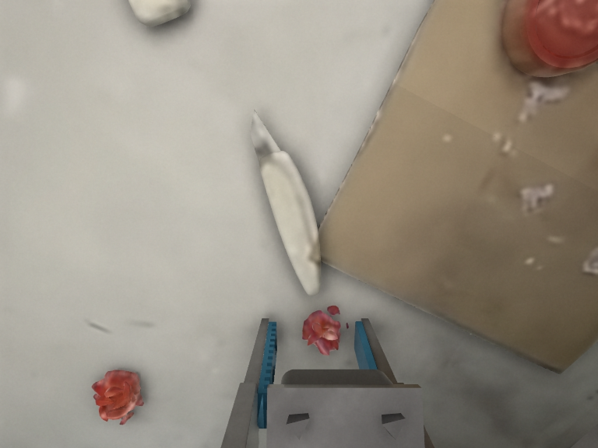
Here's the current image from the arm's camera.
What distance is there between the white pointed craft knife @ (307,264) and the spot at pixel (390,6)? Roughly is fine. about 11 centimetres
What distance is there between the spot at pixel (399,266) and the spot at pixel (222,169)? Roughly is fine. about 9 centimetres
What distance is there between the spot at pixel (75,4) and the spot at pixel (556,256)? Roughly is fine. about 23 centimetres
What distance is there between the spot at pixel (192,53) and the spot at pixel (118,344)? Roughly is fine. about 14 centimetres
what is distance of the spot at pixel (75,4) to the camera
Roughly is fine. about 13 centimetres
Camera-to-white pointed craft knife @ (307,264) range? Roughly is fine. about 15 centimetres
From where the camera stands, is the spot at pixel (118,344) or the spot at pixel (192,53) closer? the spot at pixel (192,53)
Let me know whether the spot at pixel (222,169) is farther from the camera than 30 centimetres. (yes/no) no
